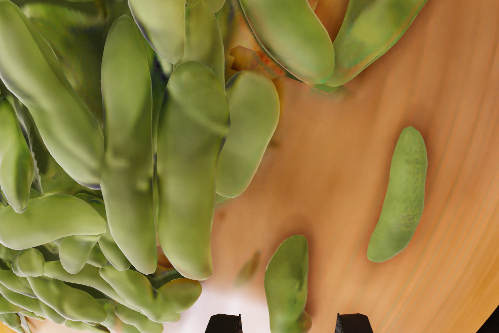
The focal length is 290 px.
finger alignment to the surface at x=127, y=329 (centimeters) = left: 6, down: 2
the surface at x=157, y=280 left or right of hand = left
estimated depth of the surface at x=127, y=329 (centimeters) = 8
